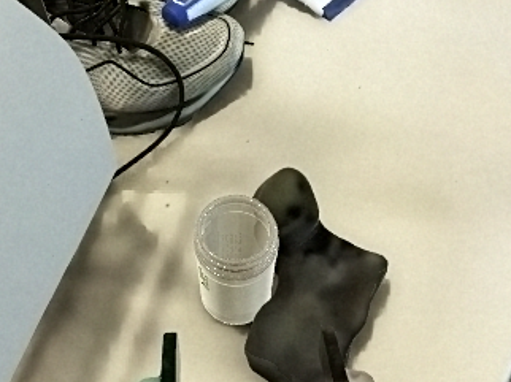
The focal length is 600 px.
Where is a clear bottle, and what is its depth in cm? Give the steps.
Location: (232, 270)
Endpoints: (197, 259), (276, 259)
Size in the image = 276 − 197 = 79 px
Physical size ≈ 4.4 cm
Depth = focal length × physical size ÷ size in the image = 600 × 4.4 ÷ 79 = 33.4 cm
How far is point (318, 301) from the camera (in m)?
0.378
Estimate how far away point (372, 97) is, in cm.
48.1
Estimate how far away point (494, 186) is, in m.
0.434
